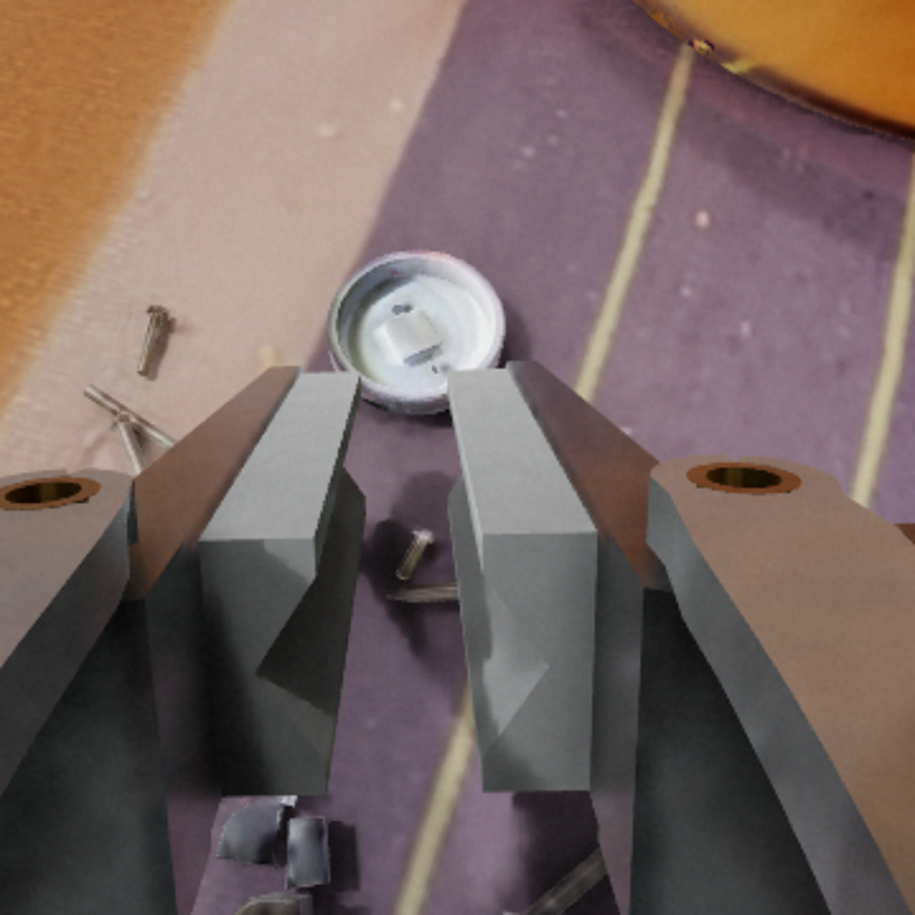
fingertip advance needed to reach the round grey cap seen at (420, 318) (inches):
1.3
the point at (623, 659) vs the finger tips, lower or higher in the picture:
lower
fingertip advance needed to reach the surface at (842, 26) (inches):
1.7
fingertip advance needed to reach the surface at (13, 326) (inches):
1.5
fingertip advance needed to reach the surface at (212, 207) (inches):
2.0
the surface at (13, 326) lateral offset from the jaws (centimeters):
left: 6.4
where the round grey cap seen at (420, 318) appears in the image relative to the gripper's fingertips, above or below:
above
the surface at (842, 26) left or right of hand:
right
